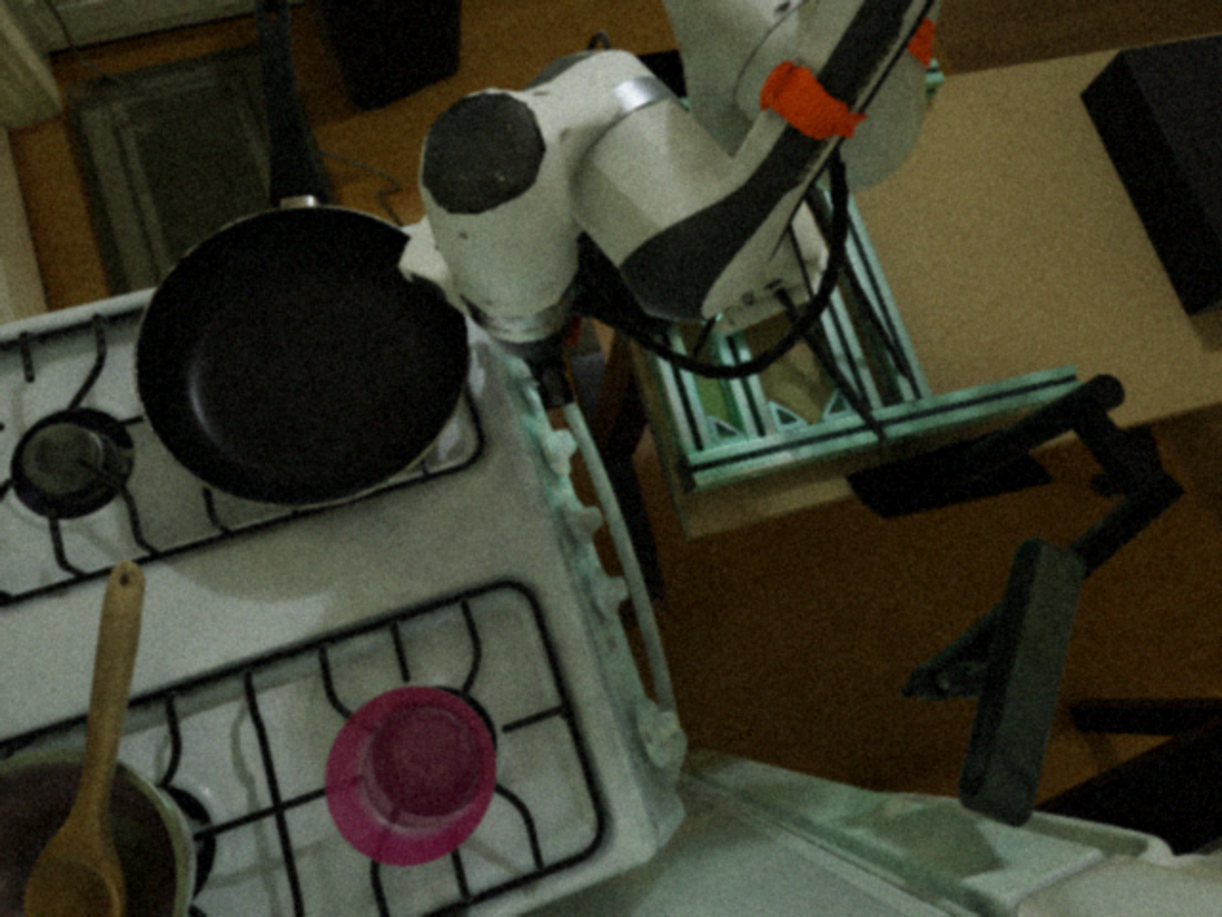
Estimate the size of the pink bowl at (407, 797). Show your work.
Actual size ≈ 12.0 cm
Edge pixels: (324, 776), (495, 776)
Apparent size = 495 - 324 = 171 px
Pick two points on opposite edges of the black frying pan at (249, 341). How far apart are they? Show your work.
Actual size ≈ 22.7 cm
Edge pixels: (213, 233), (469, 324)
Apparent size = √((469 - 213)² + (324 - 233)²) = 272 px
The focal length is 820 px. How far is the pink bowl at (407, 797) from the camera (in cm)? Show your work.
Distance = focal length · actual size / apparent size = 820 · 12.0 / 171 = 57.5 cm
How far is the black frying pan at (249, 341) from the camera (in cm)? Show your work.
Distance = focal length · actual size / apparent size = 820 · 22.7 / 272 = 68.4 cm
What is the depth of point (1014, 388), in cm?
98.6
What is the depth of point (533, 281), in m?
0.51
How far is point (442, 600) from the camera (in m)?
0.69
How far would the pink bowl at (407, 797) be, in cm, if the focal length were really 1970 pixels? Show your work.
Distance = focal length · actual size / apparent size = 1970 · 12.0 / 171 = 138.2 cm
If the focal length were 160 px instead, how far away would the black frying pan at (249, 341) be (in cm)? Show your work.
Distance = focal length · actual size / apparent size = 160 · 22.7 / 272 = 13.4 cm
